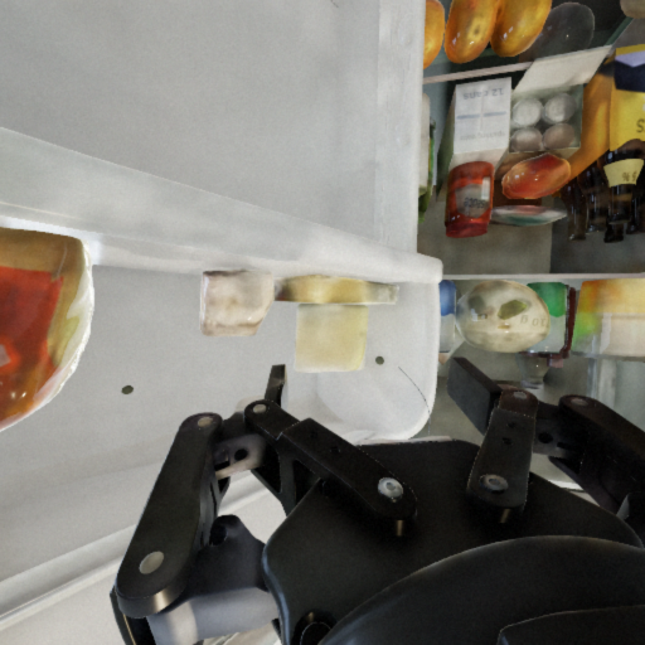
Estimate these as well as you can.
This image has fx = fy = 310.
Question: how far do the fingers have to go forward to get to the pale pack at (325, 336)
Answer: Approximately 1.0 inches

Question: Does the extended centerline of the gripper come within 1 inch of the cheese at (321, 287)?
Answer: No

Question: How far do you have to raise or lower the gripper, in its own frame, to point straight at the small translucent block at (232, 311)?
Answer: Up by 1.2 inches

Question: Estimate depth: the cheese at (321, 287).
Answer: Approximately 7.5 inches

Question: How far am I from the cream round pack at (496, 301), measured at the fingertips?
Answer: Approximately 15.8 inches

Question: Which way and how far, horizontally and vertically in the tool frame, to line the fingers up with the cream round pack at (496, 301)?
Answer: Right by 10.6 inches, down by 1.4 inches

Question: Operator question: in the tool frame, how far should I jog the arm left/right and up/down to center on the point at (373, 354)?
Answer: Right by 1.2 inches, down by 1.3 inches

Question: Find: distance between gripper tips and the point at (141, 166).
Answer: Approximately 7.5 inches

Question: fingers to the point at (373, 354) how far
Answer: Approximately 4.2 inches

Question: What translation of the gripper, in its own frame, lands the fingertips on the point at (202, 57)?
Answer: Left by 4.1 inches, up by 7.7 inches, forward by 4.7 inches

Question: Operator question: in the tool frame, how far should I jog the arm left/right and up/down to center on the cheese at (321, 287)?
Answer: Left by 0.8 inches, up by 1.6 inches

